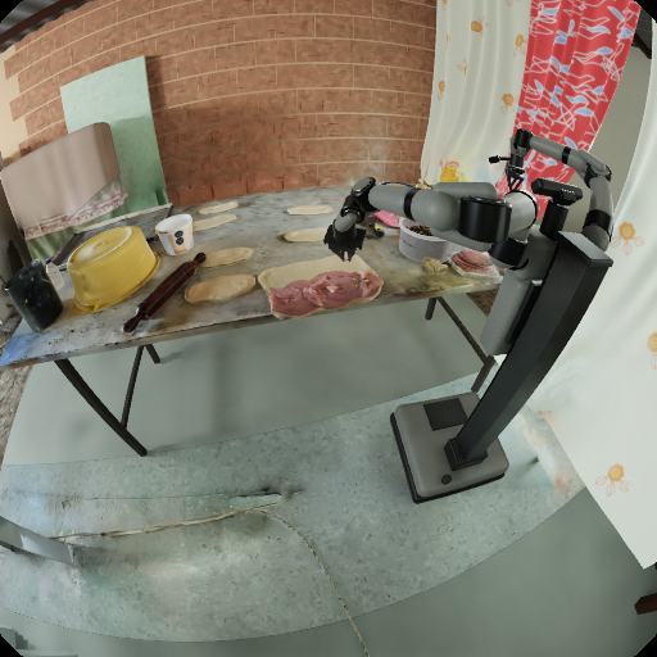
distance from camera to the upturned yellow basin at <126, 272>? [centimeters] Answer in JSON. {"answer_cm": 82.6}
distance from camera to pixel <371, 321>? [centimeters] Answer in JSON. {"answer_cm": 215.6}
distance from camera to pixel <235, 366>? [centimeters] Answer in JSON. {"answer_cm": 186.1}
